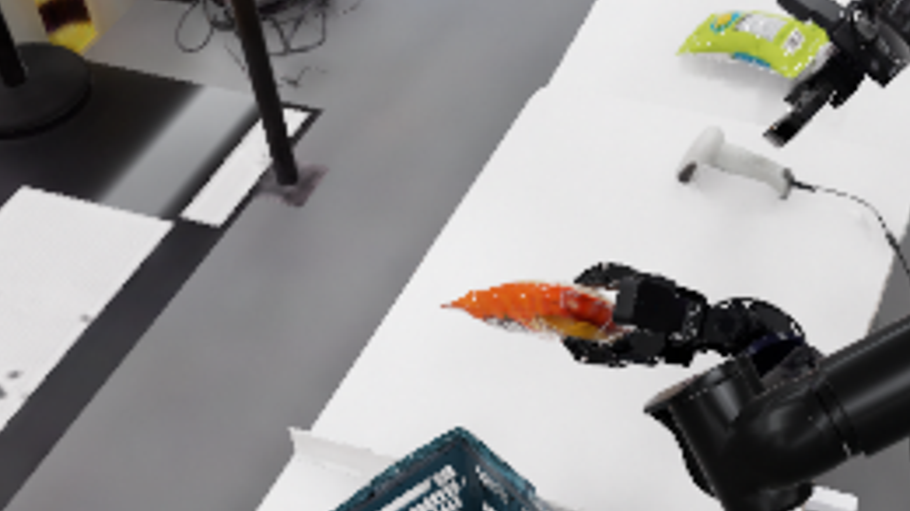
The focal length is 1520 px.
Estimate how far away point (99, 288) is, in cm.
318.8
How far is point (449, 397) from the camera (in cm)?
190.8
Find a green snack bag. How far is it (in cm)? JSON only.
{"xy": [792, 43], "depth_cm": 233.7}
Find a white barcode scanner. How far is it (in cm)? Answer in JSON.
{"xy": [705, 152], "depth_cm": 211.1}
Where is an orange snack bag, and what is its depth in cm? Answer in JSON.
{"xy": [533, 306], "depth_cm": 165.7}
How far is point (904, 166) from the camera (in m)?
2.167
